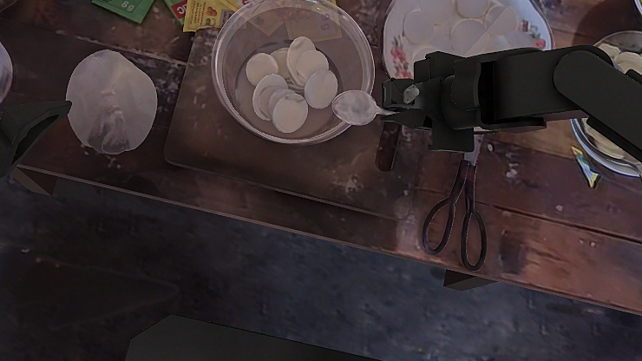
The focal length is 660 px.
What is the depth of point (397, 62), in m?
0.81
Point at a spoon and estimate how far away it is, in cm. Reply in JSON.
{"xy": [363, 108], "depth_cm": 70.8}
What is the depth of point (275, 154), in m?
0.78
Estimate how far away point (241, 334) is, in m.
1.25
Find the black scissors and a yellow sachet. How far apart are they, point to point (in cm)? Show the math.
Black scissors: at (470, 170), depth ≈ 80.7 cm
Yellow sachet: at (204, 11), depth ≈ 82.2 cm
Offset across the image ≈ 38.5 cm
Depth offset = 82.2 − 80.7 = 1.5 cm
Straight-line distance = √(offset across the image² + depth offset²) = √(38.5² + 1.5²) = 38.5 cm
